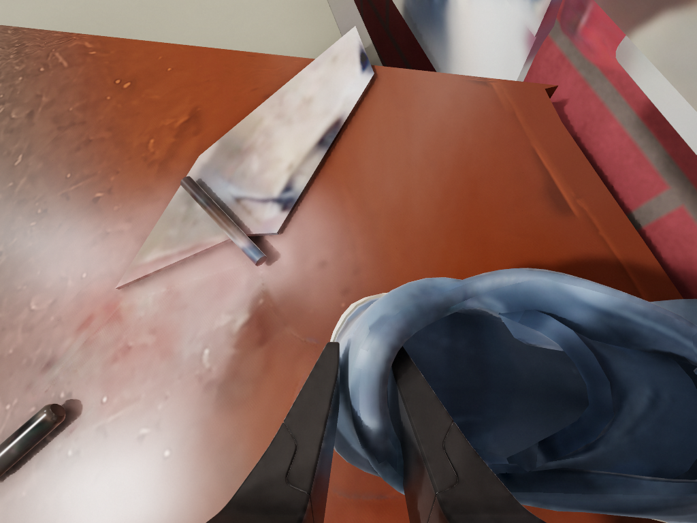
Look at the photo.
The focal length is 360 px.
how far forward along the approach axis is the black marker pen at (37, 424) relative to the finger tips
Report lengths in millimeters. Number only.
40
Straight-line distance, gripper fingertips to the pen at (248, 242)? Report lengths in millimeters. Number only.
152
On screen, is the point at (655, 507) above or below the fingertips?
below
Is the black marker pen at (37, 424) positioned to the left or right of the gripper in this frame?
left
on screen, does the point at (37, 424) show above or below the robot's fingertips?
below
